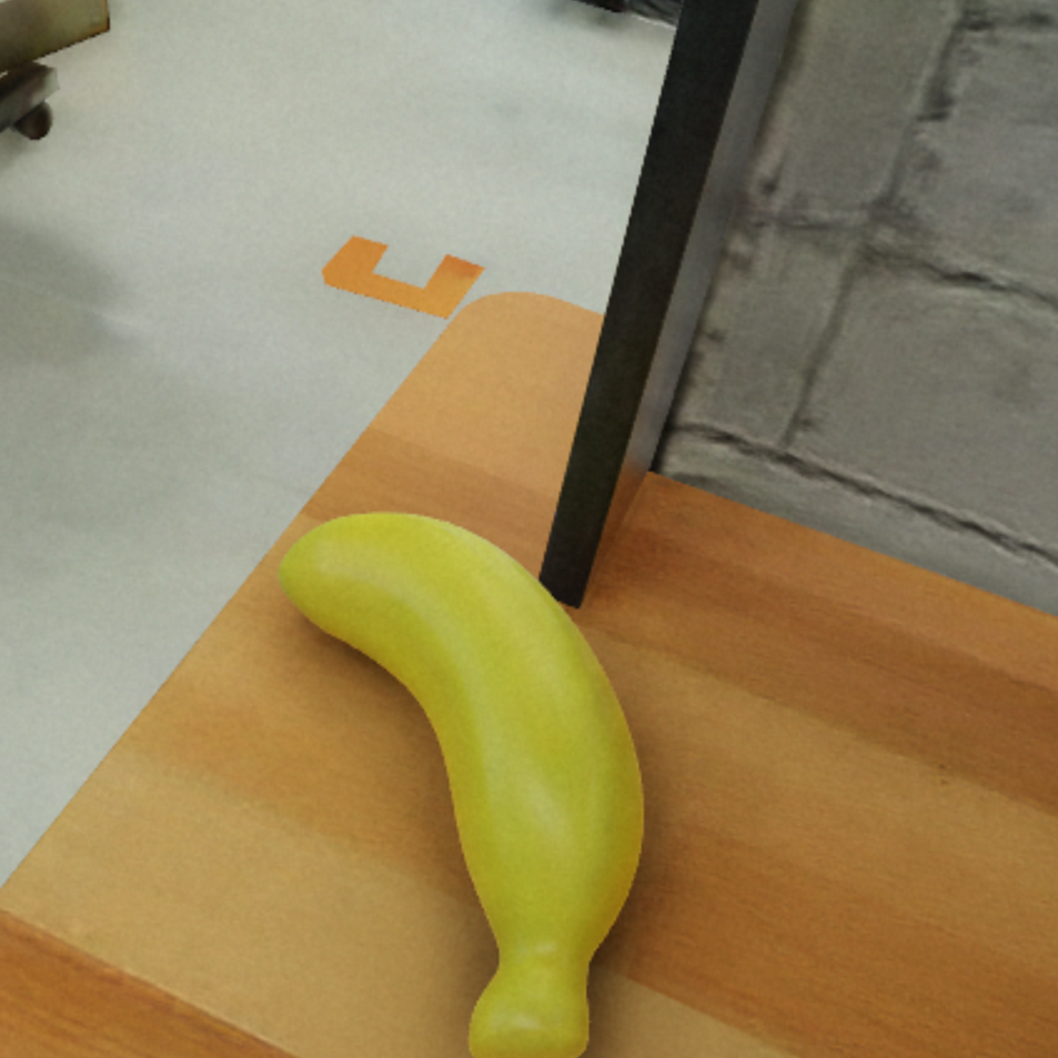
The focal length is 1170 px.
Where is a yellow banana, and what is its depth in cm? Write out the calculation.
Position in the image: (482, 640)
Endpoints: (396, 514), (586, 978)
Size in pixels = √((586 − 396)² + (978 − 514)²) = 501 px
True size ≈ 7.7 cm
Depth = focal length × true size / size in pixels = 1170 × 7.7 / 501 = 18.0 cm
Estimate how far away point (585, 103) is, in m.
1.61
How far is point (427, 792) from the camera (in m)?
0.19
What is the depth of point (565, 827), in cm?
15.9
